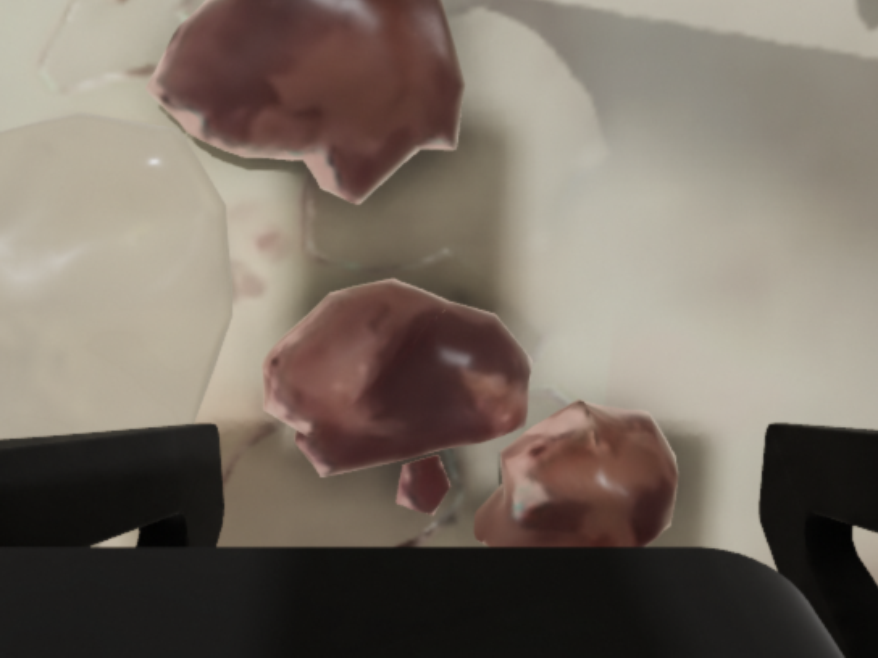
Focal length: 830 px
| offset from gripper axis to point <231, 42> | Left by 1.7 inches, up by 2.3 inches. |
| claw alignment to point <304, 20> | Left by 1.2 inches, up by 2.4 inches. |
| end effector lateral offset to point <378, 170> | Left by 0.8 inches. |
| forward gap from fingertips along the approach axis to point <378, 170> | 2.0 inches. |
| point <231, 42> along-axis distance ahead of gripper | 1.8 inches. |
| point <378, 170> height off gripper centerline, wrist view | Up by 1.4 inches. |
